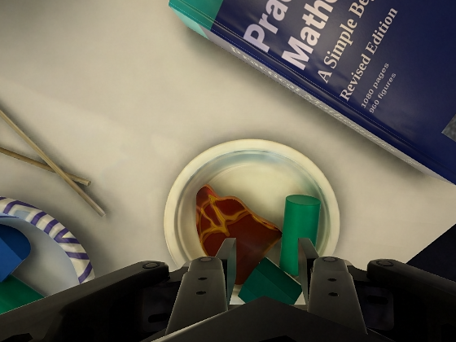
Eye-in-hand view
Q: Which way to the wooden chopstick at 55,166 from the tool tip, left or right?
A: Should be left.
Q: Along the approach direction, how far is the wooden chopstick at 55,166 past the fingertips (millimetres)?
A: Approx. 77 mm.
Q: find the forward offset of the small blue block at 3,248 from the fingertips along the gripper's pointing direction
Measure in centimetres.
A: The small blue block at 3,248 is 8 cm ahead.
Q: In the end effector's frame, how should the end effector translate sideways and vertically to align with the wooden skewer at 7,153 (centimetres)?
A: To center the wooden skewer at 7,153 on the tool axis, the gripper moves 22 cm to the left and 6 cm up.
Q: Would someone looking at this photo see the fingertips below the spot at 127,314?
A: No.
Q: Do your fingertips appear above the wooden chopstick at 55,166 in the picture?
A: No.
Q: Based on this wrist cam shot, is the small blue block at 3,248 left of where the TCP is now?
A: yes
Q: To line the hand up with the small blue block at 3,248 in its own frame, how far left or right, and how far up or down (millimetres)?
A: Move 219 mm to the left and 17 mm down.
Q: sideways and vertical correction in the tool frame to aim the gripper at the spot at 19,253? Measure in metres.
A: To center the spot at 19,253 on the tool axis, the gripper moves 0.21 m to the left and 0.02 m down.
